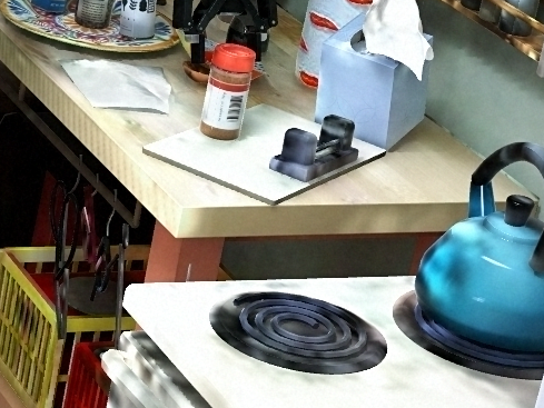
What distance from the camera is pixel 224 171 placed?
2.695 m

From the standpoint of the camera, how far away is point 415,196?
2767 mm

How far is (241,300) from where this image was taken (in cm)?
233.0

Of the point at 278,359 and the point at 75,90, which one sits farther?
the point at 75,90

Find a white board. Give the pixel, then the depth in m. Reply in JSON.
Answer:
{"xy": [243, 163], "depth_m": 2.733}

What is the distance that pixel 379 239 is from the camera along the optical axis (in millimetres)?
3201

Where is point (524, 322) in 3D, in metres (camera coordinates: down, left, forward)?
(0.128, -0.271, 2.319)

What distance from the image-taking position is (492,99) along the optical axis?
9.670ft

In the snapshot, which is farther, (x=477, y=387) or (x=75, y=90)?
(x=75, y=90)

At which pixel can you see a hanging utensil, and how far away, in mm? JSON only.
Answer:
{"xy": [120, 279], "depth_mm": 2821}

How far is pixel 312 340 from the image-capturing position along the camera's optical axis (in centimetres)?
227.0

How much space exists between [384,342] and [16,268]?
40.79 inches

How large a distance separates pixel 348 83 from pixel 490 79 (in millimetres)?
211

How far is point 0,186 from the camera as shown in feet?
11.857

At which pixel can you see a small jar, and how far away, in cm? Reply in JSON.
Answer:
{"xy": [96, 19], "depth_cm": 311.7}

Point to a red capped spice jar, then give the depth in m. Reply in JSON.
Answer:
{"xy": [215, 111], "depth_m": 2.780}

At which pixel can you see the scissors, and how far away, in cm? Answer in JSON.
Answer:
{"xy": [62, 225], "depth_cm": 297.8}

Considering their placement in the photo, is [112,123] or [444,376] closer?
[444,376]

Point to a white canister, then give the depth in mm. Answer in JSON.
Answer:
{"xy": [141, 18], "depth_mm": 3089}

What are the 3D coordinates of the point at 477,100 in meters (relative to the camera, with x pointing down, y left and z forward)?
(-0.142, -0.283, 2.977)

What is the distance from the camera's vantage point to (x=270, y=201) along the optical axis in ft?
8.656

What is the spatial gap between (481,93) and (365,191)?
1.020ft

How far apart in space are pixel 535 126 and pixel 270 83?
16.33 inches
